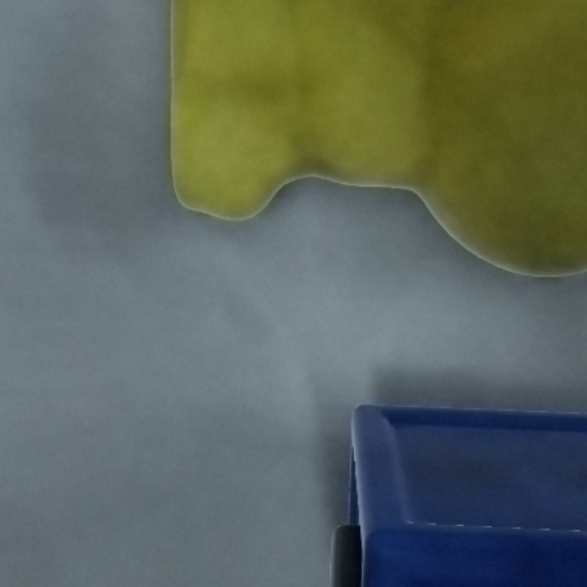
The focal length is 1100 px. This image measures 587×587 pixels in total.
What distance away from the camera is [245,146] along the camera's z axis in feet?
0.546

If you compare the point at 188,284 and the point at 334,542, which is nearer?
the point at 334,542

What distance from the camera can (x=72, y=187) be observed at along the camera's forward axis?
19.9cm

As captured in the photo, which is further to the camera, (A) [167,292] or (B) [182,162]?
(A) [167,292]

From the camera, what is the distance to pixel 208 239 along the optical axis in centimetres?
19.9

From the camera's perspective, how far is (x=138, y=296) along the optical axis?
202 millimetres

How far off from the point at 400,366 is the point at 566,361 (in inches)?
1.17

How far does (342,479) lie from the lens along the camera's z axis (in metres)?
0.207

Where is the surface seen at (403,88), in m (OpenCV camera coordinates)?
(0.016, -0.029, 0.160)

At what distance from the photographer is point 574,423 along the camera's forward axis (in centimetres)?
17.2

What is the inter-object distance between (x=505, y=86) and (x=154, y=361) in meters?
0.085

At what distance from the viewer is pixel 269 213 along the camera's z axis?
0.649ft

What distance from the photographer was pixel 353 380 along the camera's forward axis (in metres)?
0.203

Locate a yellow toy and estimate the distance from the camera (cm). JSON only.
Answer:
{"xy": [274, 8], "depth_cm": 16.2}

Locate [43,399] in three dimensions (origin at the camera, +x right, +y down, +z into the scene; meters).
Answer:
(-0.048, 0.020, 0.207)

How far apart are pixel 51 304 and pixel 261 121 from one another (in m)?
0.062

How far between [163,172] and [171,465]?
55 millimetres
